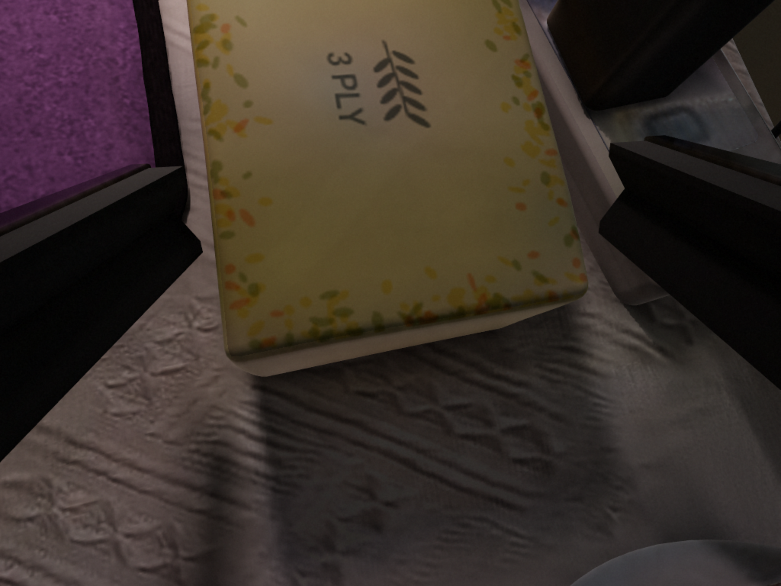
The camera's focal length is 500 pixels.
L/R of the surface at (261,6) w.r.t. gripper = left
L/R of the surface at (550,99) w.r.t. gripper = right
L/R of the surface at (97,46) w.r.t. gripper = left
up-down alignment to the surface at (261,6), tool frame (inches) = up by 1.6
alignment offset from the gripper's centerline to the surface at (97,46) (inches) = left by 3.8, then up by 1.2
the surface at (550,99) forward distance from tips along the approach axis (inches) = 1.9
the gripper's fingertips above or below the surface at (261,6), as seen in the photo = below
